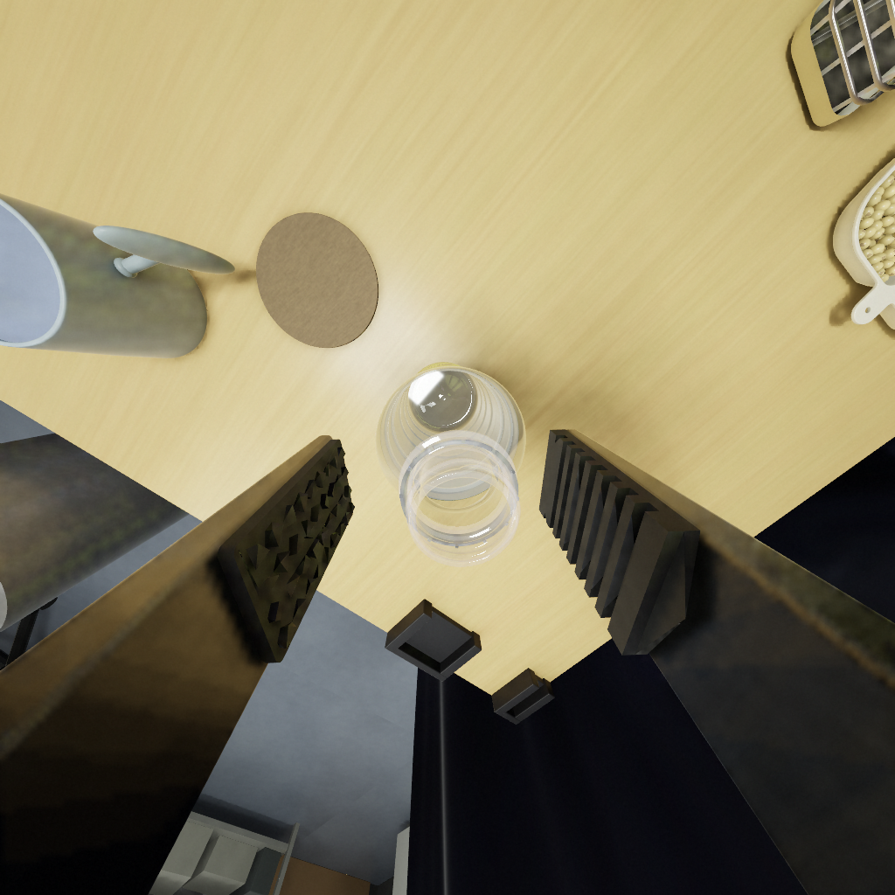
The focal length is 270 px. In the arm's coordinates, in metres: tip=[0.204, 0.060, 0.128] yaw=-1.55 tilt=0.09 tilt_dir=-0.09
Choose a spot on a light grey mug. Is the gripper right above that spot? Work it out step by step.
Light grey mug: at (52, 277)
Spot straight below the gripper: (440, 394)
Gap right in the image ≈ -0.286 m
Gap up in the image ≈ 0.092 m
Image right, in the arm's axes = (cos(yaw), sin(yaw)) = (cos(-1.55), sin(-1.55)) = (0.021, -1.000)
Image up, in the arm's axes = (-sin(yaw), cos(yaw)) = (1.000, 0.021)
Move = gap right · image right + gap up · image up = -0.286 · (0.021, -1.000) + 0.092 · (1.000, 0.021) = (0.086, 0.288) m
Target = tip + move = (0.204, 0.060) + (0.086, 0.288) = (0.290, 0.348) m
Length of the move = √(0.086² + 0.288²) = 0.301 m
Lined up (within 0.02 m)? 0.301 ≥ 0.02, so no
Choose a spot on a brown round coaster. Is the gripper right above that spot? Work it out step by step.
Brown round coaster: at (308, 302)
Spot straight below the gripper: (440, 394)
Gap right in the image ≈ -0.112 m
Gap up in the image ≈ 0.078 m
Image right, in the arm's axes = (cos(yaw), sin(yaw)) = (cos(-1.55), sin(-1.55)) = (0.021, -1.000)
Image up, in the arm's axes = (-sin(yaw), cos(yaw)) = (1.000, 0.021)
Move = gap right · image right + gap up · image up = -0.112 · (0.021, -1.000) + 0.078 · (1.000, 0.021) = (0.076, 0.114) m
Target = tip + move = (0.204, 0.060) + (0.076, 0.114) = (0.280, 0.174) m
Length of the move = √(0.076² + 0.114²) = 0.137 m
Lined up (within 0.02 m)? 0.137 ≥ 0.02, so no
